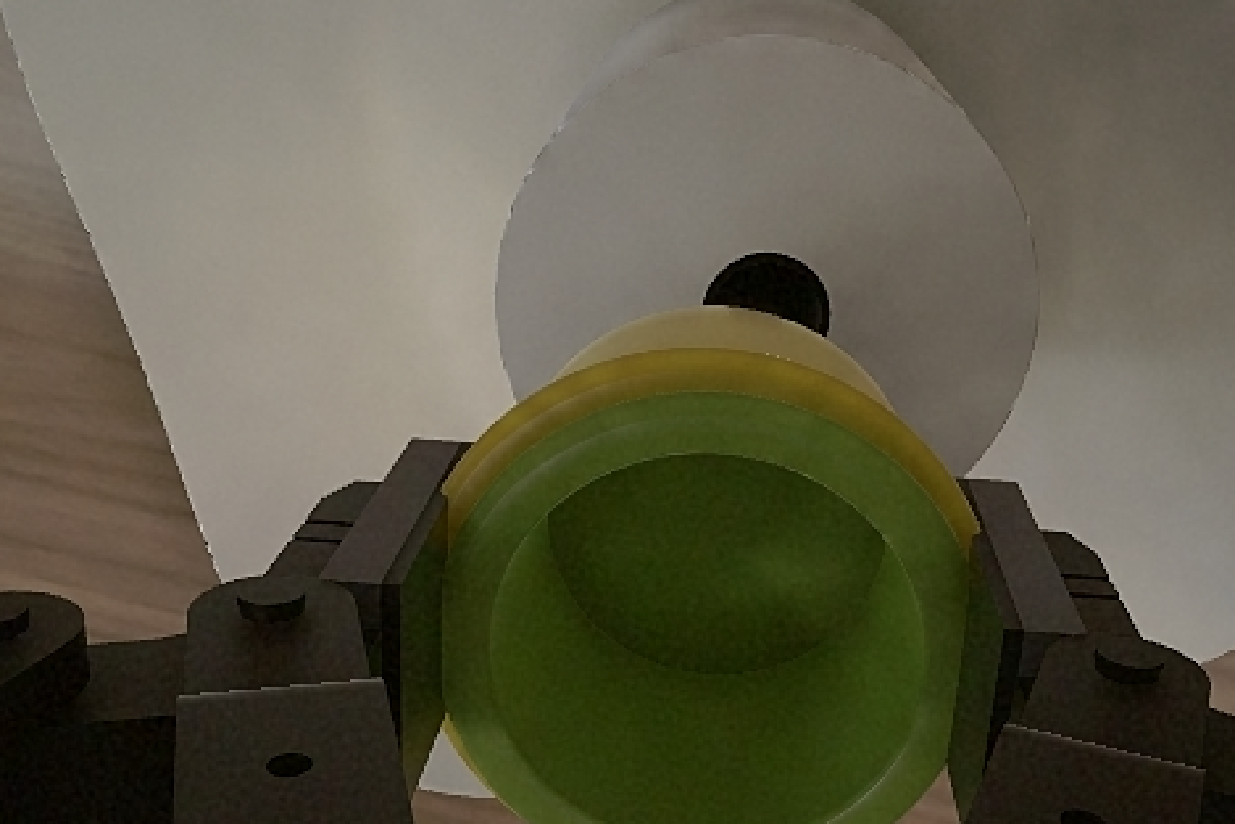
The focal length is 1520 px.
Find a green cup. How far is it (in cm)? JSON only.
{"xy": [772, 675], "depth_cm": 17.4}
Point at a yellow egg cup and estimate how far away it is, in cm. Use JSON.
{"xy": [685, 367], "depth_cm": 13.2}
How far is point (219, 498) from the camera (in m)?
0.279
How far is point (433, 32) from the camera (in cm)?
26.0
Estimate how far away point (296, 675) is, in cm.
10.3
